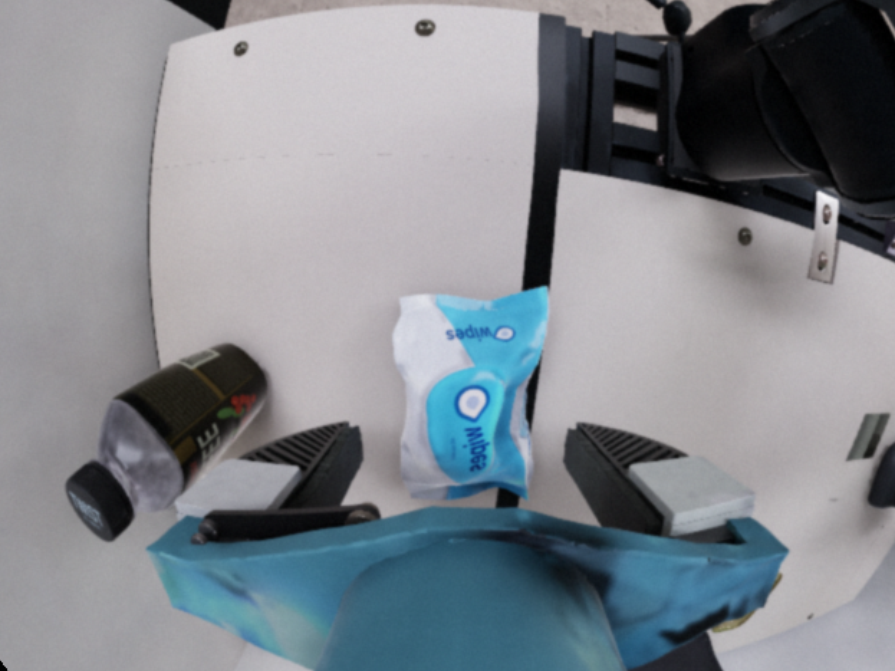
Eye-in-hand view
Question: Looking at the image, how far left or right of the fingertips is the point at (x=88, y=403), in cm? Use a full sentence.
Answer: The sideways correction needed to align the end effector with the point at (x=88, y=403) is 27.5 cm to the left.

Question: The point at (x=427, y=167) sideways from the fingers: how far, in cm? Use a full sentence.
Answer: The side offset from the fingertips to the point at (x=427, y=167) works out to 2.3 cm to the left.

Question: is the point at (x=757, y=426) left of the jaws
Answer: no

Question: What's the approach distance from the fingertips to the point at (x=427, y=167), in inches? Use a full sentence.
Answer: Measured along the approach axis, the fingertips are short of the point at (x=427, y=167) by 2.5 in.

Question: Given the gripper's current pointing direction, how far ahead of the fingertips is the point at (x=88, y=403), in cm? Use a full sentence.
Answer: Moving straight along its axis, the tool tip reaches the level of the point at (x=88, y=403) after 1.1 cm.

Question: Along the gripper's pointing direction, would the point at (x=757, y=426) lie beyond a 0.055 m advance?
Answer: yes

